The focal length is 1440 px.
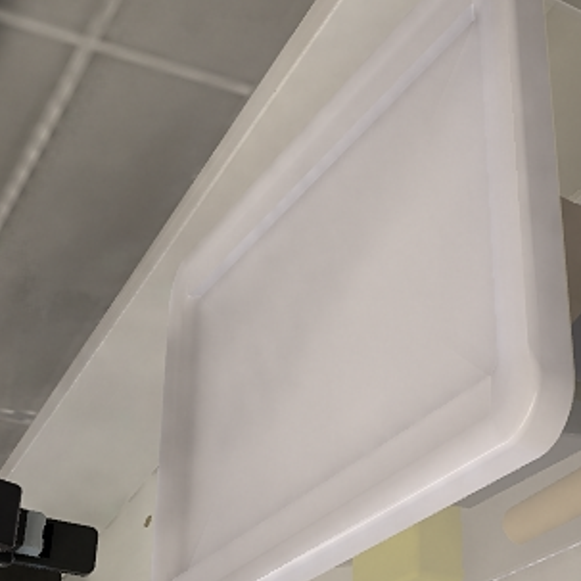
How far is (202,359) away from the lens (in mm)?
734

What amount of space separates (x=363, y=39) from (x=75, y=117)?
179 mm

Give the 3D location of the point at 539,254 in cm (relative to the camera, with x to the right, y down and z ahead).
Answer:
(8.0, -1.2, 46.5)

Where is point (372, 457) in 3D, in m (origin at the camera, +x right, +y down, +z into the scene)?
(0.030, 0.061, 0.532)

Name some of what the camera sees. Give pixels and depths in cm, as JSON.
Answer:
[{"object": "bin lid", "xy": [438, 240], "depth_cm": 53.3}]

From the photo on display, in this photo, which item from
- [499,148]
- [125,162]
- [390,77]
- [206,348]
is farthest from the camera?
[125,162]

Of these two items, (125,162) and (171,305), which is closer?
(171,305)

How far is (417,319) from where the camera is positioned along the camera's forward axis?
0.535 m

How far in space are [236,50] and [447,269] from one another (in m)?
0.300

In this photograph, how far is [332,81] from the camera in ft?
2.536

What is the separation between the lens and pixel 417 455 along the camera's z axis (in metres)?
0.502

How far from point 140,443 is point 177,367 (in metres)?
0.357

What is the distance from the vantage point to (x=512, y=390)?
45.3cm

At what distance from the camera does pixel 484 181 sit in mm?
511

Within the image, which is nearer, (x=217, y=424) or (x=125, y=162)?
(x=217, y=424)

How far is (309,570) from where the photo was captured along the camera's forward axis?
574 mm

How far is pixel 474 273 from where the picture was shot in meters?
0.504

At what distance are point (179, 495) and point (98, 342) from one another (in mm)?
287
